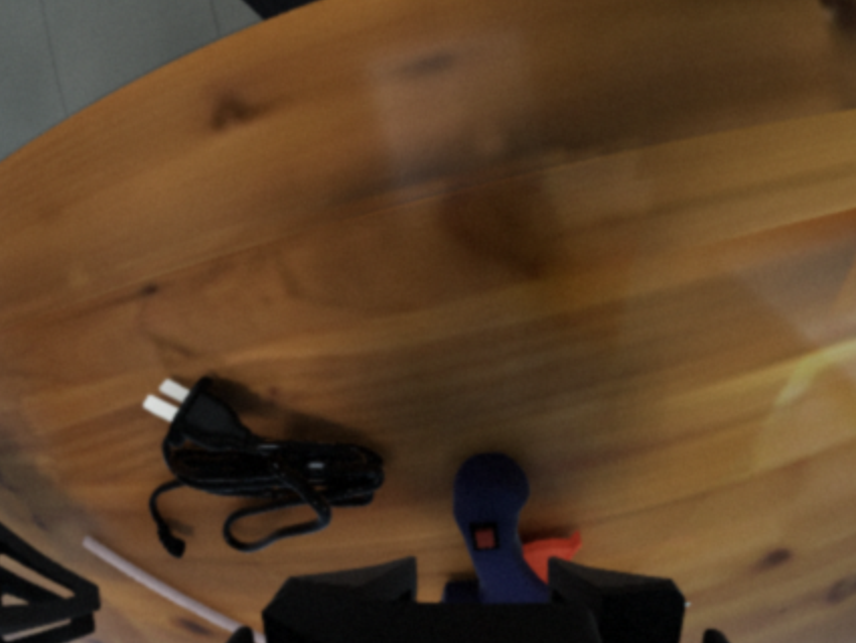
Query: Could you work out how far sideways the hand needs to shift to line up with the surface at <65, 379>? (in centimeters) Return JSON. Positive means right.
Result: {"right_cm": -19.2}
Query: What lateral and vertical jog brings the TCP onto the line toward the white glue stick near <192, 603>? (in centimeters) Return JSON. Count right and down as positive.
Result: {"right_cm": -17.1, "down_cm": 8.2}
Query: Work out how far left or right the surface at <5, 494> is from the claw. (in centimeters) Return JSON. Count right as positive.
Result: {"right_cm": -30.8}
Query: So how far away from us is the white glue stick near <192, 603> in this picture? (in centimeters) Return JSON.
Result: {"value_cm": 23.9}
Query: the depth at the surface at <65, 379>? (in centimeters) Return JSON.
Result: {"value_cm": 19.0}
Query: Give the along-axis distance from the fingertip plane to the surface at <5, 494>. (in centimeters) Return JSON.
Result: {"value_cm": 5.4}
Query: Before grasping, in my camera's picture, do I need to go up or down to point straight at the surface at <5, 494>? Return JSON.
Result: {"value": "down"}
